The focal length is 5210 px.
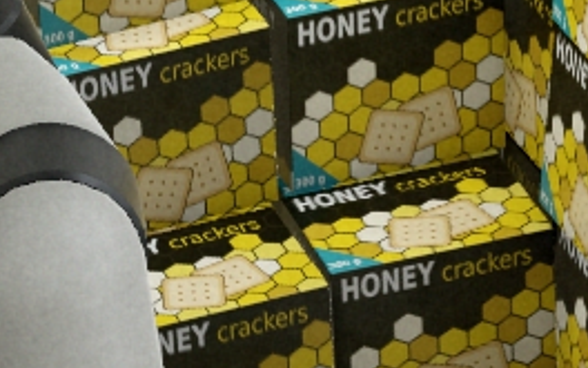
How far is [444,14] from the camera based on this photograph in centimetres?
319.2

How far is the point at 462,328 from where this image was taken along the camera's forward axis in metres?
3.175

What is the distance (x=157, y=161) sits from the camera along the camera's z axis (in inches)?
124.55

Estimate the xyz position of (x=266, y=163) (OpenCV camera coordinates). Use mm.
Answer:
(-17, -12, 3196)

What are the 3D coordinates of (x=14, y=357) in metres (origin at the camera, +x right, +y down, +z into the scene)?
(-0.127, 0.079, 2.366)

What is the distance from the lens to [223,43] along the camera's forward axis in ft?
10.307

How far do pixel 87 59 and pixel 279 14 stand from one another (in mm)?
126

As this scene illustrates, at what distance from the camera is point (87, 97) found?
10.241 ft

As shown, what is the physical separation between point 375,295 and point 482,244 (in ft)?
0.237

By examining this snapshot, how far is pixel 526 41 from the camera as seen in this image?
319.8cm

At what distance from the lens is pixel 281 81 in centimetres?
318.8

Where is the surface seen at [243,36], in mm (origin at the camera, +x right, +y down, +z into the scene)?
(-30, -89, 3145)

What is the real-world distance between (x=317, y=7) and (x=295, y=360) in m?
0.215

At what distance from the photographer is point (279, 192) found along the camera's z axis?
10.570ft

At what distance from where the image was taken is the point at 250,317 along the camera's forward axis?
310.6 centimetres
